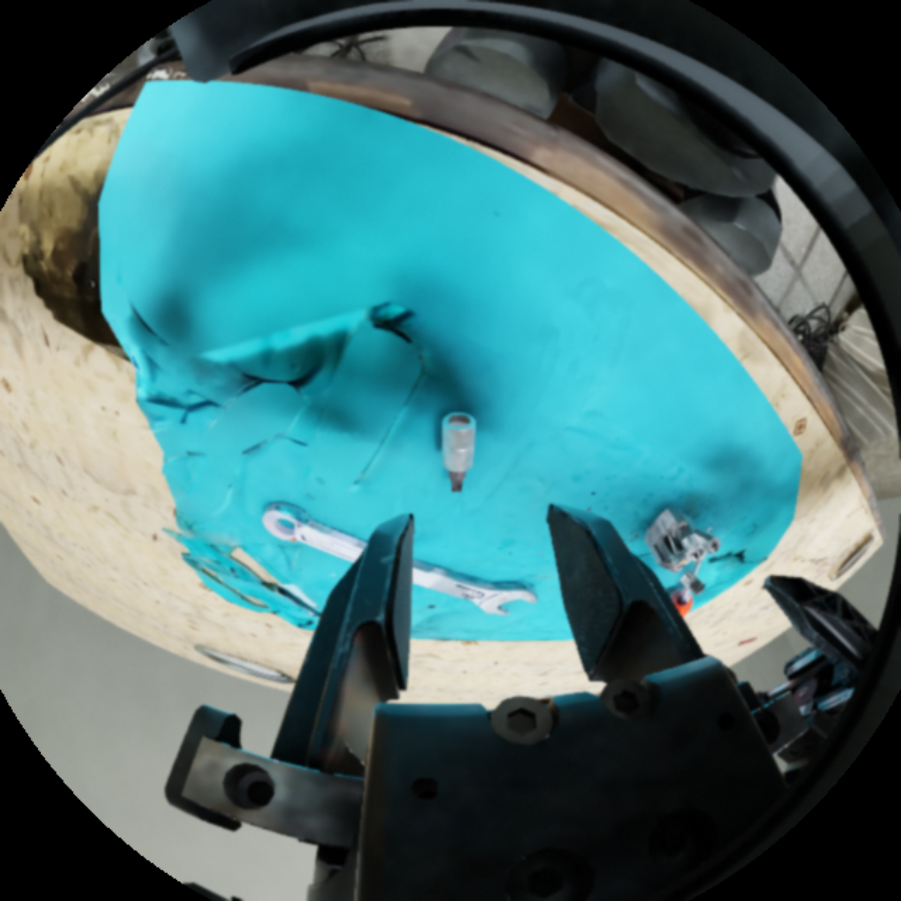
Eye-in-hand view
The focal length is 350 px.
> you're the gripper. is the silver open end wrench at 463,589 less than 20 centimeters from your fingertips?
yes
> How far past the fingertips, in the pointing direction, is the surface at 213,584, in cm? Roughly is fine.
roughly 7 centimeters
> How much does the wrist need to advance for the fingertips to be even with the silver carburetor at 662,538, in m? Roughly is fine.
roughly 0.04 meters
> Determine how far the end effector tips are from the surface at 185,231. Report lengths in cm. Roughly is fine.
roughly 14 centimeters
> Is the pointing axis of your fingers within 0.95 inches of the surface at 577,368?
no
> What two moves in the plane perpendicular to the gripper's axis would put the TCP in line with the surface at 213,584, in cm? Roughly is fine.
left by 19 centimeters, down by 12 centimeters
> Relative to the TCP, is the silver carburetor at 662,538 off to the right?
yes
